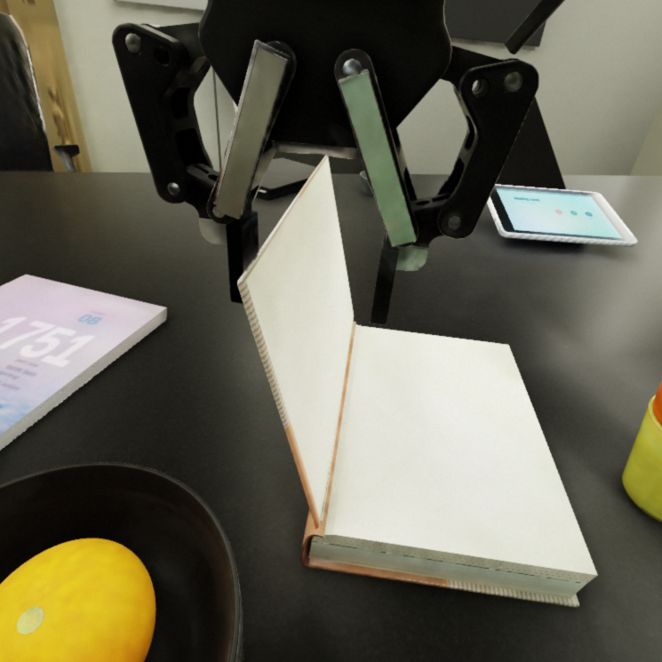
[request] what is distance between the open book seen at (391,478) and the surface at (403,595)
Measure in m.
[reply] 0.071 meters
[request] In three-dimensional space, how far apart are the yellow rounded fruit seen at (37,637) and the white tablet seen at (585,220) in m?
[reply] 0.940 meters
[request] How far is the yellow rounded fruit seen at (37,637) from me, looking through this camera in m?
[reply] 0.182 meters
[request] depth from camera for the white tablet seen at (585,220)
Measure in m.
[reply] 0.798 meters
[request] What is the distance between the surface at (573,277) and the surface at (420,610), measured point to point in m?
[reply] 0.612 meters
[request] Where along the depth axis is the open book seen at (391,478), counting from the camera in m?
[reply] 0.314 meters
